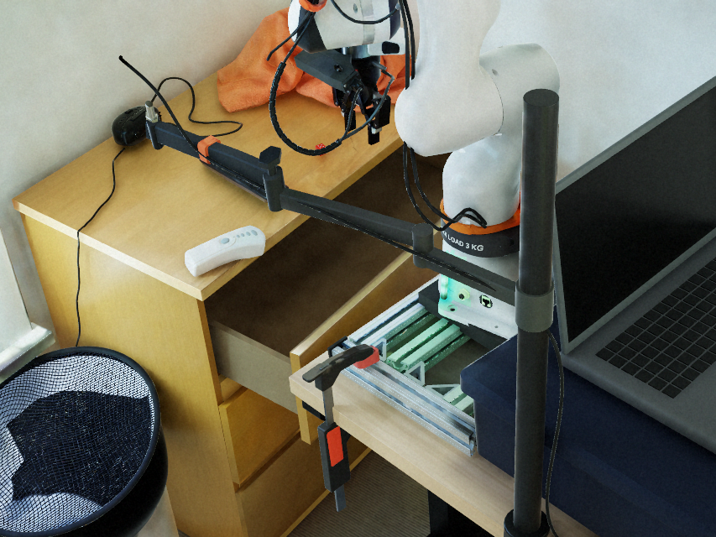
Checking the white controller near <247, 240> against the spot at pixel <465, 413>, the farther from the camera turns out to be the white controller near <247, 240>.
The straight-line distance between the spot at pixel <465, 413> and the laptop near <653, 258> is 0.34 m.
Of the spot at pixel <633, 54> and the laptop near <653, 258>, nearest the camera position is the laptop near <653, 258>.
